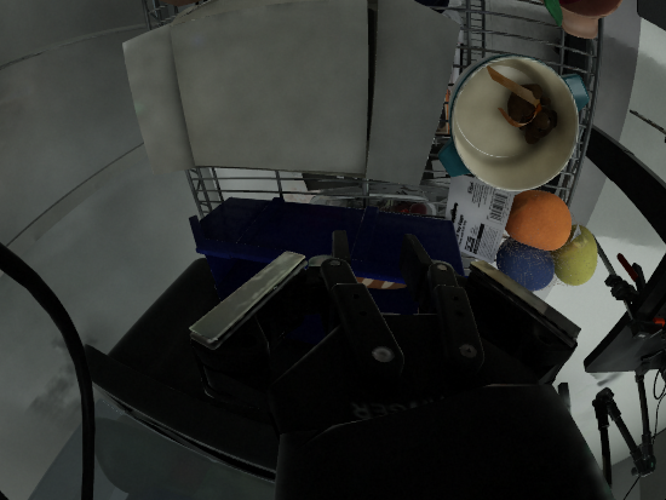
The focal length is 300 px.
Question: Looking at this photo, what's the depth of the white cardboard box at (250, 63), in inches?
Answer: Close to 6.3 in.

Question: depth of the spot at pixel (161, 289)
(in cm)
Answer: The camera is 107.1 cm from the spot at pixel (161, 289).

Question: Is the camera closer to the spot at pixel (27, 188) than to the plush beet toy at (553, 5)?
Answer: no

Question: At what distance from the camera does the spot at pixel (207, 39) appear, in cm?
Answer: About 15.1 cm from the camera.

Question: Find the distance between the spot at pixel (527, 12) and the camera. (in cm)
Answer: Depth: 59.7 cm.

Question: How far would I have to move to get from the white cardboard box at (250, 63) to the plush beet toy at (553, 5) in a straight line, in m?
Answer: Around 0.236 m.

